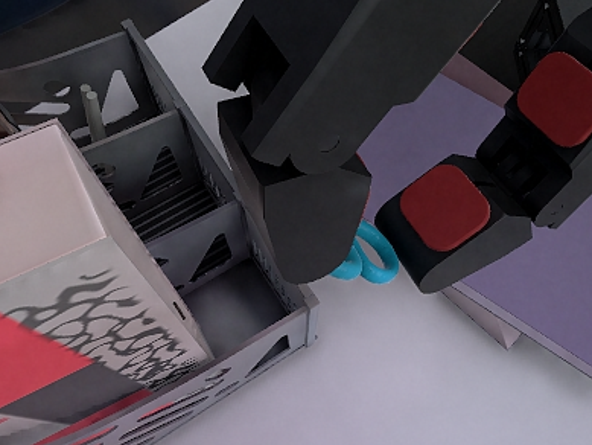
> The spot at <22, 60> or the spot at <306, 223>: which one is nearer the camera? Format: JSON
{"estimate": "spot at <306, 223>"}
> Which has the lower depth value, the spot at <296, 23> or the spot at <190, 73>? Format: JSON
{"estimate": "spot at <296, 23>"}
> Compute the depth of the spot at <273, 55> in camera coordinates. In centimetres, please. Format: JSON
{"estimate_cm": 15.0}
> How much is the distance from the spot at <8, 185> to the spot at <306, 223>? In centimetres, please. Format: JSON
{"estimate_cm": 8.0}
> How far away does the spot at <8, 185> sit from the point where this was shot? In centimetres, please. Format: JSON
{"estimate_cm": 14.6}
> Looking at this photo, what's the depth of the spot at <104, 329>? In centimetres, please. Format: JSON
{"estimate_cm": 18.8}
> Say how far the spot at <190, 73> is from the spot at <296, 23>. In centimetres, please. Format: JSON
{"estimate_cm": 38.1}
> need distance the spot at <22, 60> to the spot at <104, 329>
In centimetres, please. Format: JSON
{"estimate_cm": 141.1}
